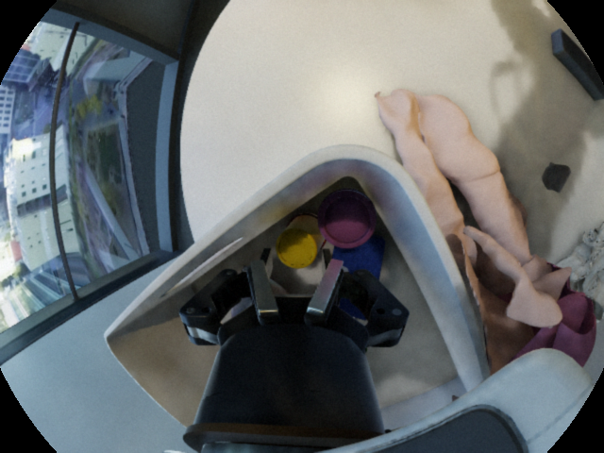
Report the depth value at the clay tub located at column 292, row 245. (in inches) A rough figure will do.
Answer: Around 8 inches
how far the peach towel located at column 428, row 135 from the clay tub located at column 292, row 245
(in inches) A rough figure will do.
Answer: Around 7 inches
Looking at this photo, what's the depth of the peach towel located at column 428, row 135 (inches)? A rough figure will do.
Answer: Around 7 inches
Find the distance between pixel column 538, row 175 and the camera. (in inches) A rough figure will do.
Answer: Around 7 inches
